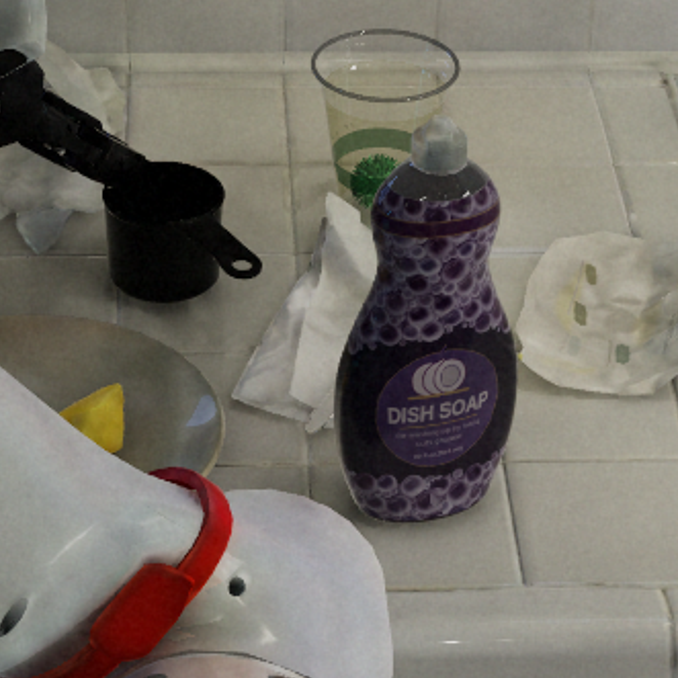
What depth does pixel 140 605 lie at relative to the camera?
2.890ft

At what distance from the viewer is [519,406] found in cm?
146.7

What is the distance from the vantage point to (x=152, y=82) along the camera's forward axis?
1.783 m

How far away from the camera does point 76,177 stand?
164.6 cm

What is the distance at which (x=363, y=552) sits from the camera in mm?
973

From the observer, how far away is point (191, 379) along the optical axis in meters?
1.432

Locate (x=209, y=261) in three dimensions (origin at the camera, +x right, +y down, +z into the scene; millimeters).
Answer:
(-80, -48, 1543)

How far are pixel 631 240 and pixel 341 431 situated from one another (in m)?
0.348

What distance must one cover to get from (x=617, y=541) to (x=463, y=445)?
101 mm

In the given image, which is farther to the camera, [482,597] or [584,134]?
[584,134]

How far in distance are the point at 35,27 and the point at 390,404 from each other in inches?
11.03

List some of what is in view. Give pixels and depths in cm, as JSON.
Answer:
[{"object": "black measuring cup", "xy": [148, 255], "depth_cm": 152.1}, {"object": "crumpled wrapper", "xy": [613, 302], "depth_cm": 156.0}, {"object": "purple bottle", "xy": [406, 465], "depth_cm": 134.7}]

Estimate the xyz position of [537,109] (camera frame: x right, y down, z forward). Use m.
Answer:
(0.141, -0.163, 1.763)

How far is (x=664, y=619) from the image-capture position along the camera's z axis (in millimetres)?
1307

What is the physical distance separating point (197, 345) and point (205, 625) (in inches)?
24.68

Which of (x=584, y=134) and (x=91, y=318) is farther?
(x=584, y=134)

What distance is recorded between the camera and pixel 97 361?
4.800 ft

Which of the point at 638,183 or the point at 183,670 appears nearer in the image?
the point at 183,670
